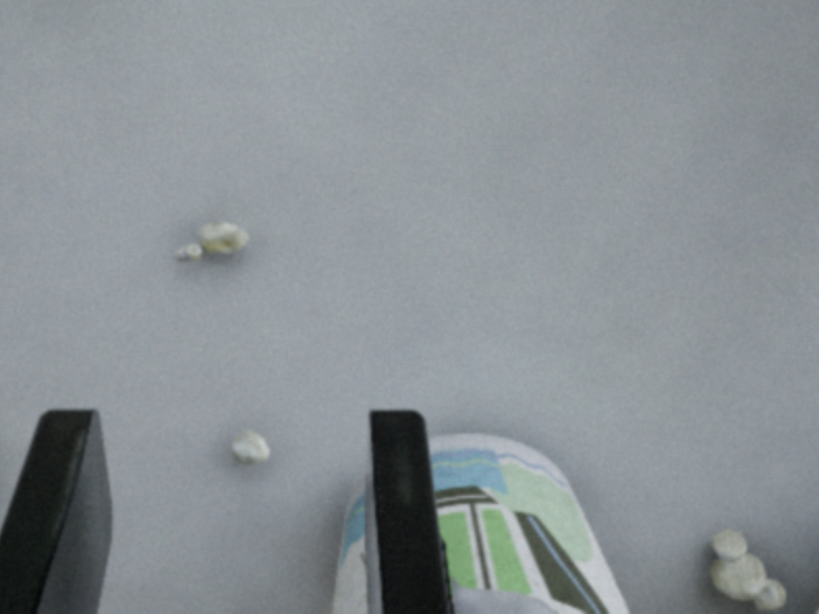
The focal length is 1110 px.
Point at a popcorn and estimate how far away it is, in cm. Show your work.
Position in the image: (749, 579)
Endpoints: (721, 592), (760, 560)
Size in the image = sqrt((760 - 721)^2 + (592 - 560)^2) = 50 px
Real size: about 1.3 cm
Depth = focal length * real size / size in the image = 1110 * 1.3 / 50 = 28.9 cm
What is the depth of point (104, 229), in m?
0.242
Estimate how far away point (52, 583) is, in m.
0.113
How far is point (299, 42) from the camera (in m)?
0.220
